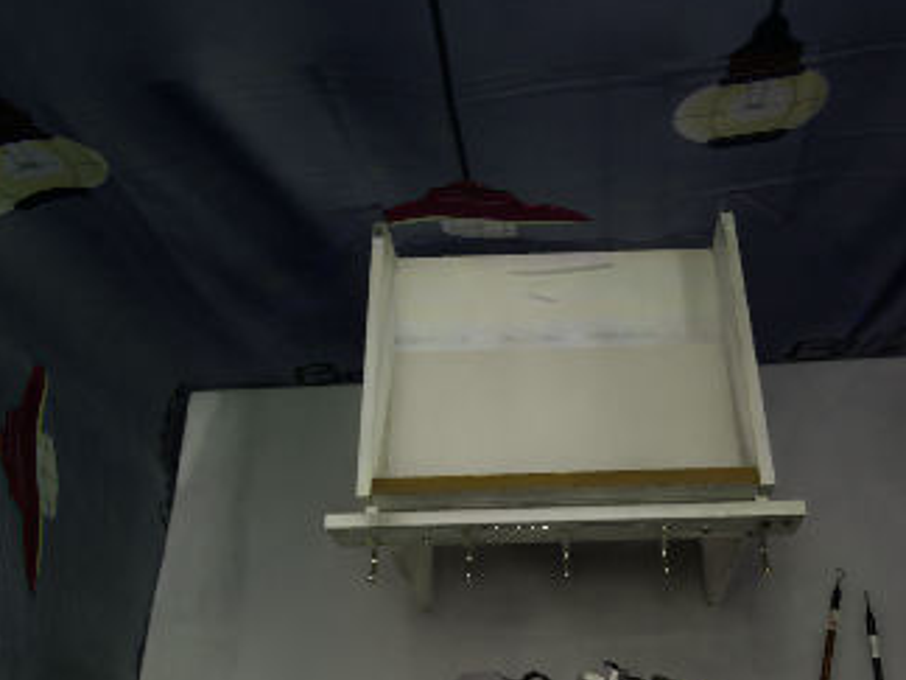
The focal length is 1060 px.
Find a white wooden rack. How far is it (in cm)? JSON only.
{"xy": [664, 390], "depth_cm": 94.5}
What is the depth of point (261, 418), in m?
1.320
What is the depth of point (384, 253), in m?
0.958
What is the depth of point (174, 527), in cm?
125.7
